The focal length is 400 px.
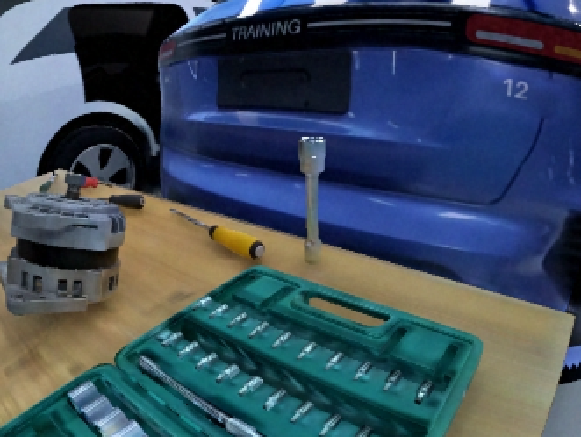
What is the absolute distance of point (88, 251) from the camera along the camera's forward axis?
1.208ft

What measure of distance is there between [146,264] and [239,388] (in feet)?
0.956

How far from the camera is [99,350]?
0.342 metres

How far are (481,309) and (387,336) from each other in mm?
136

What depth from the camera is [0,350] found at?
0.337 metres

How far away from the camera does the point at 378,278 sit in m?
0.443

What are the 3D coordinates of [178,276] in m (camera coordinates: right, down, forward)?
(-0.138, 0.068, 0.469)

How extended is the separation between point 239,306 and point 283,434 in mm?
165

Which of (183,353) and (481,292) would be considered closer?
(183,353)

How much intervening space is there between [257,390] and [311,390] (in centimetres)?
4.1

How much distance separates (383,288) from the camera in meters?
0.421

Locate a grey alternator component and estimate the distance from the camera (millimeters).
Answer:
(53, 297), 339 millimeters

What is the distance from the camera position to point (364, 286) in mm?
427

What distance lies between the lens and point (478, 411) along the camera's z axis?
24.7cm

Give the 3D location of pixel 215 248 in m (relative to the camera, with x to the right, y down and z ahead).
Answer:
(-0.104, 0.039, 0.536)

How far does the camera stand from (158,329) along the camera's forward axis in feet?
1.080

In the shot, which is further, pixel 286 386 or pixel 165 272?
pixel 165 272

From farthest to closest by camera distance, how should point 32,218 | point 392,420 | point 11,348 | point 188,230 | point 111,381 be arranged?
point 188,230 > point 11,348 > point 32,218 > point 111,381 > point 392,420
